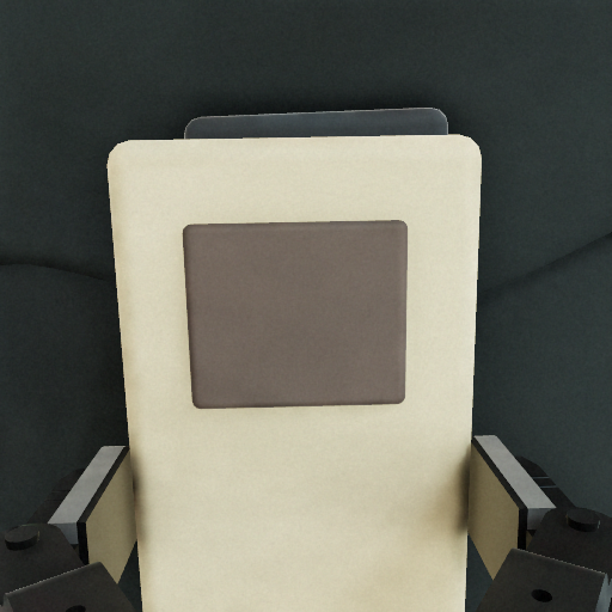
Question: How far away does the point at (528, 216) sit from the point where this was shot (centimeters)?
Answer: It's 18.3 cm away.

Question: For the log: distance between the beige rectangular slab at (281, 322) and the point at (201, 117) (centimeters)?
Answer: It comes to 7.1 cm.

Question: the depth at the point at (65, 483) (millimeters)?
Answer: Its depth is about 133 mm.

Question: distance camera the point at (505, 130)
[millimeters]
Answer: About 177 mm.

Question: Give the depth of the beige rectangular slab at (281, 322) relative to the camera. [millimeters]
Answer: Around 130 mm.

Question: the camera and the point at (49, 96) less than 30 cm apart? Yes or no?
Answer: Yes

